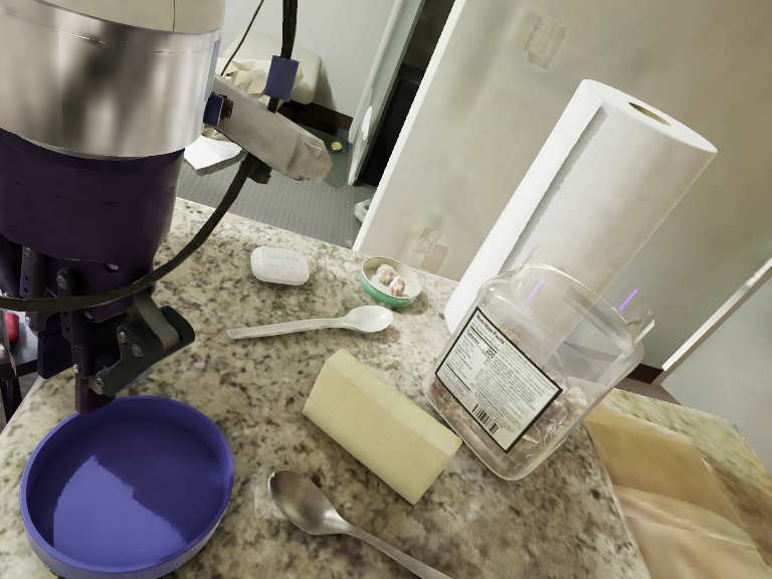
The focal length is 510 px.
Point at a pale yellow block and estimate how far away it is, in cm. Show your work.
Position in the image: (369, 427)
Endpoints: (318, 377), (439, 474)
Apparent span = √((439 - 318)² + (474 - 377)²) = 155 px
Physical span ≈ 11.4 cm
Distance from the camera = focal length × physical span / apparent span = 510 × 11.4 / 155 = 37.5 cm
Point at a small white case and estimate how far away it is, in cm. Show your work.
Position in the image: (269, 257)
Endpoints: (251, 261), (308, 270)
Apparent span = √((308 - 251)² + (270 - 261)²) = 58 px
Physical span ≈ 5.8 cm
Distance from the camera = focal length × physical span / apparent span = 510 × 5.8 / 58 = 51.0 cm
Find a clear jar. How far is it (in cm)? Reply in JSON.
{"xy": [559, 347], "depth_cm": 37.7}
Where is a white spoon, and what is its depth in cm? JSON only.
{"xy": [362, 321], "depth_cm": 53.5}
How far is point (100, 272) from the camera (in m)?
0.231
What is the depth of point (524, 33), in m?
1.568
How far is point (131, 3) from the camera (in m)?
0.155
